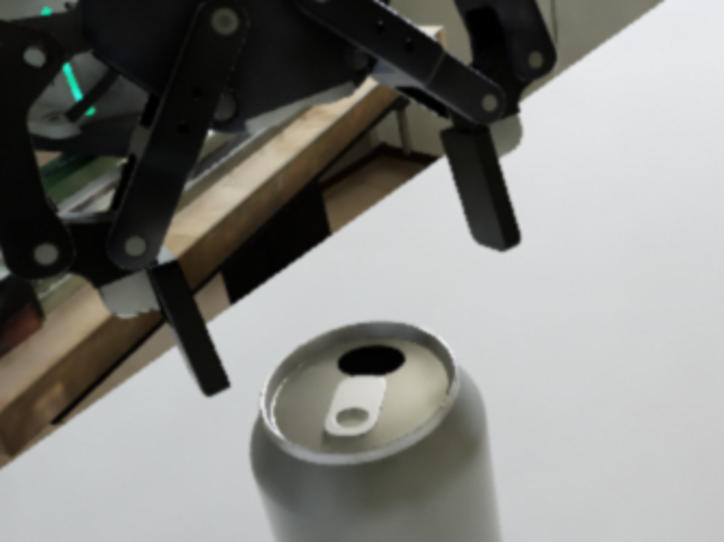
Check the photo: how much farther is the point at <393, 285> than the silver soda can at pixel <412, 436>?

That's about 11 inches.

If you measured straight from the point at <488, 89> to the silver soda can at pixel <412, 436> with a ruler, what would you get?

Around 4 inches, point to point.

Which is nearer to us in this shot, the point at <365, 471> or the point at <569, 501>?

The point at <365, 471>.

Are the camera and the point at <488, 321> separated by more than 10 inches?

yep

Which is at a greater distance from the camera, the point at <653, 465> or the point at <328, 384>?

I think the point at <653, 465>.

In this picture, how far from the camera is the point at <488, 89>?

Around 9 inches.

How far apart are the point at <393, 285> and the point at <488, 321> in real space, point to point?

Straight line: 3 inches.

